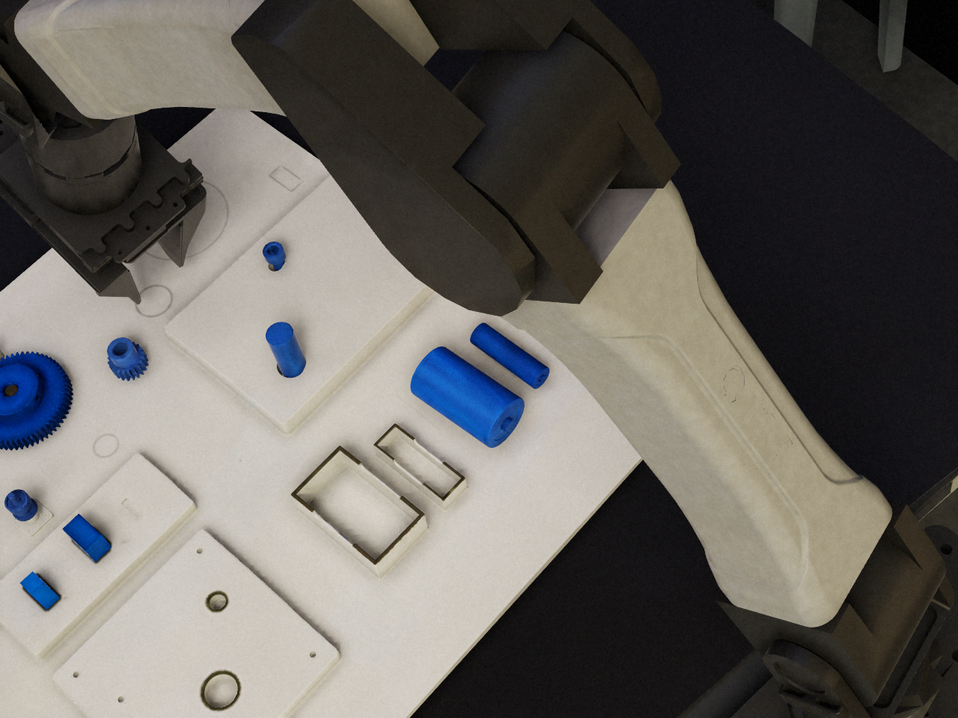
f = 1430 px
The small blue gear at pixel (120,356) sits 84 cm from the camera.
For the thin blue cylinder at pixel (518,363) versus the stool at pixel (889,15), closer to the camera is the thin blue cylinder.
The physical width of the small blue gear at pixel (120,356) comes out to 2 cm.
